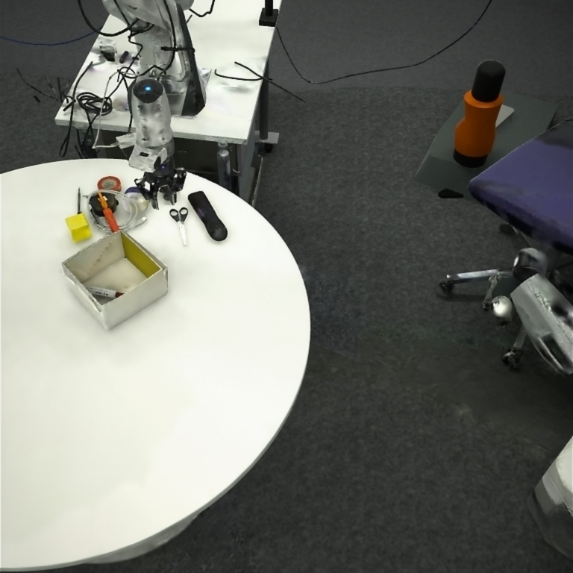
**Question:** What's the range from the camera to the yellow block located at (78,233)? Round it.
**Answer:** 1.9 m

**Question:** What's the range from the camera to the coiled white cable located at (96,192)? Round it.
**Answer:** 2.0 m

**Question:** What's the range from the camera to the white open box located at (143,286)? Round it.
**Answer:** 1.7 m

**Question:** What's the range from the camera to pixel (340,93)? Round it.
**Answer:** 3.5 m

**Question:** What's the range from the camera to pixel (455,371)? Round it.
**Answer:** 2.5 m

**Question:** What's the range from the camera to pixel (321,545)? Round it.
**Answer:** 2.1 m

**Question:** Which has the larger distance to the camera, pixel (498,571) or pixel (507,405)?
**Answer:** Pixel (507,405)

